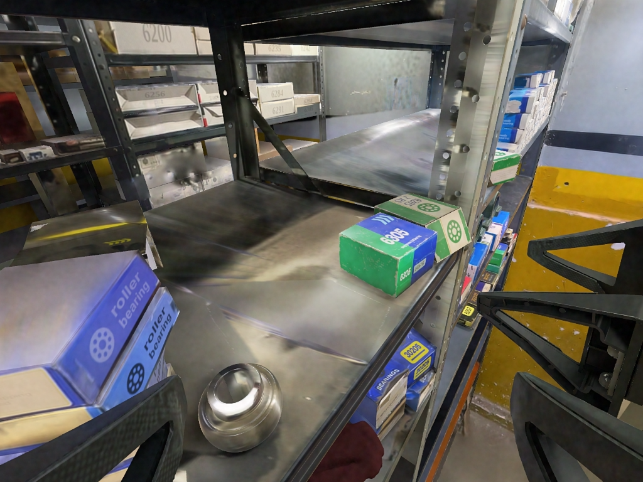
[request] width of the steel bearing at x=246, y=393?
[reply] 0.047 m
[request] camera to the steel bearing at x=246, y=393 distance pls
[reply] 0.198 m
